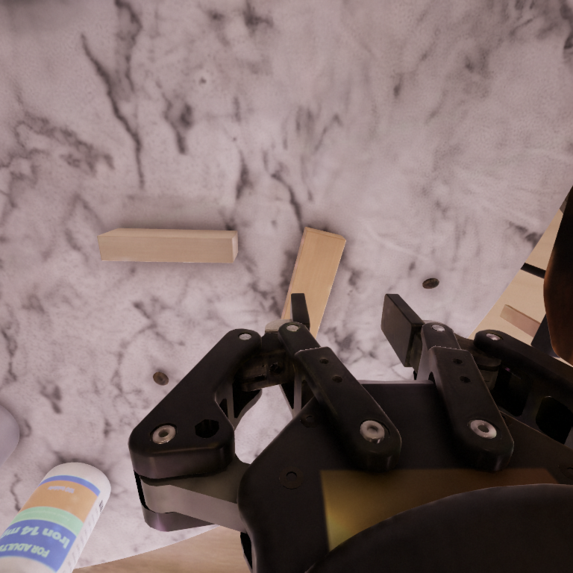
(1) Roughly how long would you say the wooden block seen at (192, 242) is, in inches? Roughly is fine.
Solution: 3 in.
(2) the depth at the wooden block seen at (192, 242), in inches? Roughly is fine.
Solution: 7 in.
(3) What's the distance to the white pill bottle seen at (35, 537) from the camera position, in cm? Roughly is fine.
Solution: 21 cm.
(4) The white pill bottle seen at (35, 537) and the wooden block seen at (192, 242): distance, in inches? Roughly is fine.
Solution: 9 in.
